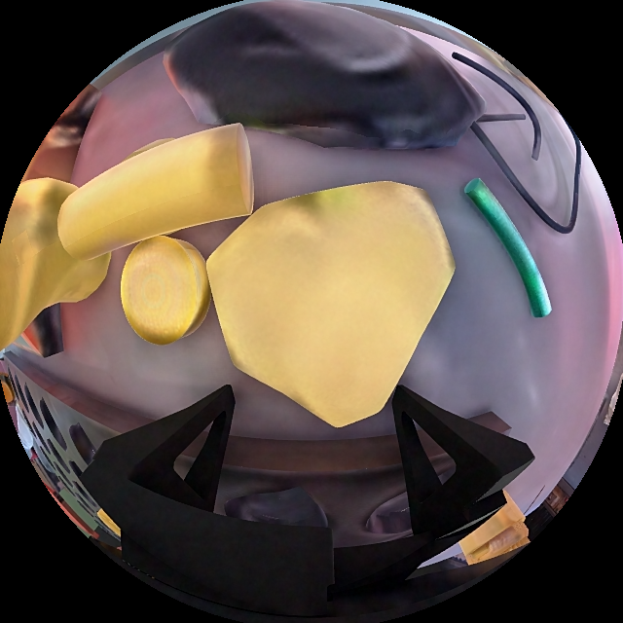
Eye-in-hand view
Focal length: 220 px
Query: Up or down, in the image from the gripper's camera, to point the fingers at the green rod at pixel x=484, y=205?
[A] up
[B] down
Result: A
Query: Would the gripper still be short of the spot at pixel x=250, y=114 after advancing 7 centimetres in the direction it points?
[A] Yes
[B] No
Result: B
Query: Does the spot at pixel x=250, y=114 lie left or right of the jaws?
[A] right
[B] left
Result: B
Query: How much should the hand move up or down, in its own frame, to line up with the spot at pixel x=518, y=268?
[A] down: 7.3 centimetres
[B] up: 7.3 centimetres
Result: B
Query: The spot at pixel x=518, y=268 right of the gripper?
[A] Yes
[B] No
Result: A
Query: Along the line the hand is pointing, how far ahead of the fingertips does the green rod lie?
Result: 1.8 centimetres.
